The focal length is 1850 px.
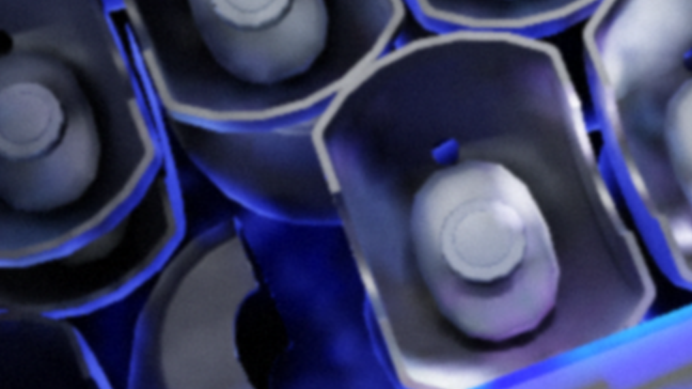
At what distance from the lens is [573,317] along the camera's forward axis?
42.2cm

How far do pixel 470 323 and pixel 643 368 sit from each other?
0.335ft

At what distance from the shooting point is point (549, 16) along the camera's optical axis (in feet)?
1.355

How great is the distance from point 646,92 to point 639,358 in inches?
4.95

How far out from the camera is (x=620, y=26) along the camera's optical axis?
423 millimetres

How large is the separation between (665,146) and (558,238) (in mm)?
34

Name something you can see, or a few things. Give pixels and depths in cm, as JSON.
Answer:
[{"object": "black loudspeaker half shell", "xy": [554, 261], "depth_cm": 42.5}]

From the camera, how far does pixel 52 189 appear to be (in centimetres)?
46.5

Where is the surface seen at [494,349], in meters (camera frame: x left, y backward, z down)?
(-0.034, -0.424, 0.036)

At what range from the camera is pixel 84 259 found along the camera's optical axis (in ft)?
1.641

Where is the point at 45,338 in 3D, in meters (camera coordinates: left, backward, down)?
(0.076, -0.474, 0.037)

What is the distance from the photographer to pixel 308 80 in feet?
1.476

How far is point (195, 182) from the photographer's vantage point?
1.719 feet

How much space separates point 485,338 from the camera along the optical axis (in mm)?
422
